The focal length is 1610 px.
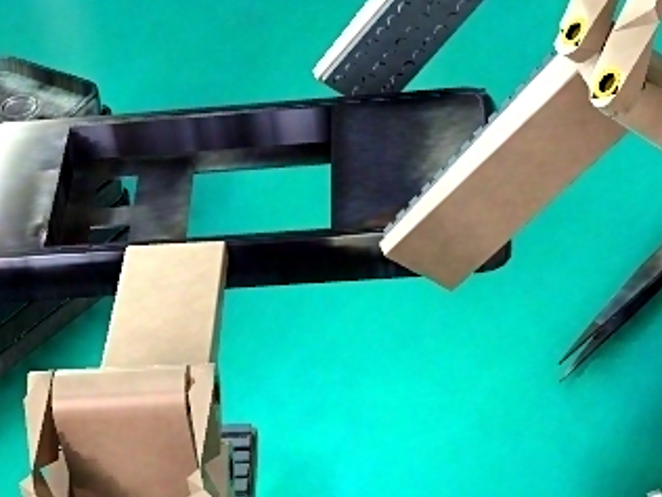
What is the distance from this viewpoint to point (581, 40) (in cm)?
31.2

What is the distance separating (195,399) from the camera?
0.259 m

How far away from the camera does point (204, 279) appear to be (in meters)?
0.315

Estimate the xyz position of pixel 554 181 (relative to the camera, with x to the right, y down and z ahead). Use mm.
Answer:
(46, -14, 337)

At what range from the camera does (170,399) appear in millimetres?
260

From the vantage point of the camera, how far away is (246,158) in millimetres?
400

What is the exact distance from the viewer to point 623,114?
0.989 feet

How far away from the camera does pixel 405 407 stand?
58.4cm

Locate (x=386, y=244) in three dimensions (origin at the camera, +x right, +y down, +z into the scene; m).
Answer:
(0.012, -0.001, 0.344)

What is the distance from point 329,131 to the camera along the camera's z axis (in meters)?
0.400

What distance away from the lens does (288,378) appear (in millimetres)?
600
